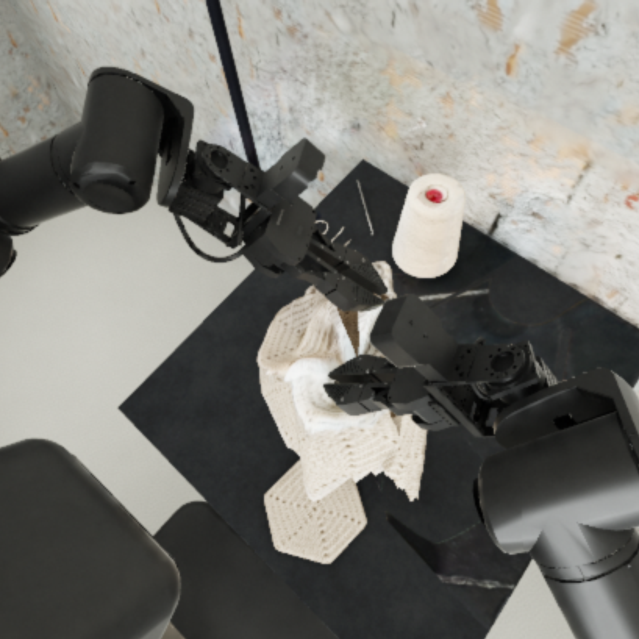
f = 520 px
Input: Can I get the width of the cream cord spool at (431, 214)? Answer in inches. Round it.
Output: The cream cord spool at (431, 214): about 4 inches.
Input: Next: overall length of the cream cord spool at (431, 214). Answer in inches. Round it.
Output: 7 inches, roughly.
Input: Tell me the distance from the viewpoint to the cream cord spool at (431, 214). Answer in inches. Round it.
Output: The cream cord spool at (431, 214) sits about 34 inches away.
